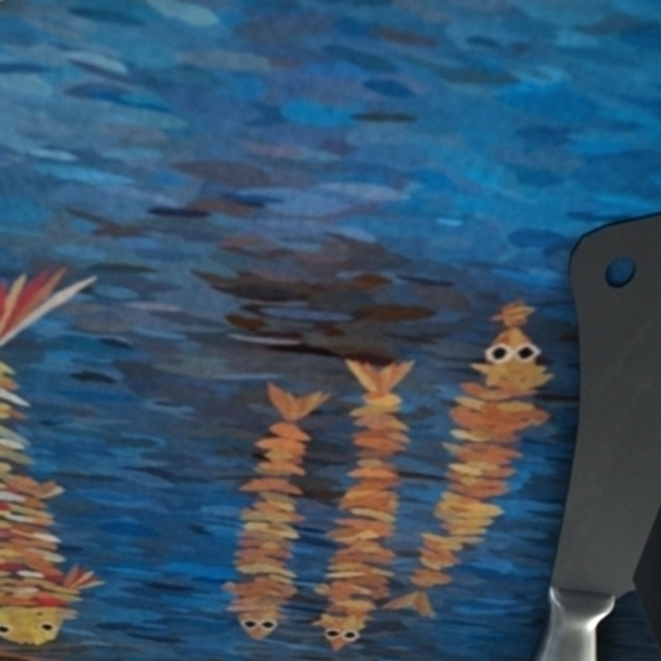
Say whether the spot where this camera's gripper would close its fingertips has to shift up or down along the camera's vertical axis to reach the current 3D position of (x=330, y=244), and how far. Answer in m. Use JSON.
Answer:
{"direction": "up", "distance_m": 0.042}

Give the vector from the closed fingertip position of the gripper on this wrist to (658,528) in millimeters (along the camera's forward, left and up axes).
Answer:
(-20, -47, -10)

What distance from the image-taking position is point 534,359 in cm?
24.0

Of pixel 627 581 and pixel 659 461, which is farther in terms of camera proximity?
pixel 627 581

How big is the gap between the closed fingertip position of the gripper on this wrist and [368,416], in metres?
0.135

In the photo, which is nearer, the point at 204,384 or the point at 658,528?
the point at 658,528

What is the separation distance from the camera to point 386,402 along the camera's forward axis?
0.822 feet

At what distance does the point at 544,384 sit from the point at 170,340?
0.124 meters

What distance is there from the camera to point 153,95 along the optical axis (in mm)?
191

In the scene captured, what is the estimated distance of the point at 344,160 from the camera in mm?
201

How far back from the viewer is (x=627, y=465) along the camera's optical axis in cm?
26.0

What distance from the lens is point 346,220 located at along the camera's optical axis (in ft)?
0.694

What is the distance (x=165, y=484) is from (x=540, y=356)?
0.465ft

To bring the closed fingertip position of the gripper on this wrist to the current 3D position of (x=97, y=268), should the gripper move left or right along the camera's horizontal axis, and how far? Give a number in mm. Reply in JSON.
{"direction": "left", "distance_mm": 67}

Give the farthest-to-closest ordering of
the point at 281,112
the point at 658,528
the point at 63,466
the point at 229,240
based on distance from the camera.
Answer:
1. the point at 63,466
2. the point at 229,240
3. the point at 281,112
4. the point at 658,528

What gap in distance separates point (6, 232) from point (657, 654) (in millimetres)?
324

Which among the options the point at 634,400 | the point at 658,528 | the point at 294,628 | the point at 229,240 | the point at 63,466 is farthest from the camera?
the point at 294,628

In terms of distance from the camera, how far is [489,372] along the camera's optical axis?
24.3cm

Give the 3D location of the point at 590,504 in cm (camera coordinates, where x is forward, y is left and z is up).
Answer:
(27.1, -9.5, -6.4)

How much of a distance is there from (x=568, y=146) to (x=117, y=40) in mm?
120

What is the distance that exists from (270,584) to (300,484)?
0.061 meters

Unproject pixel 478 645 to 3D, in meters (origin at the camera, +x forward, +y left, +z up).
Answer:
(0.333, -0.067, -0.142)

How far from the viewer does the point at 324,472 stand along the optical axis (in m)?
0.270

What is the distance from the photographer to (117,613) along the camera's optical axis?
319 mm

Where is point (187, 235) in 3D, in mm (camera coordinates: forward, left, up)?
(214, 42, 28)

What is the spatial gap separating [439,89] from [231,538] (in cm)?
18.8

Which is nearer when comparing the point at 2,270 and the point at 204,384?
the point at 2,270
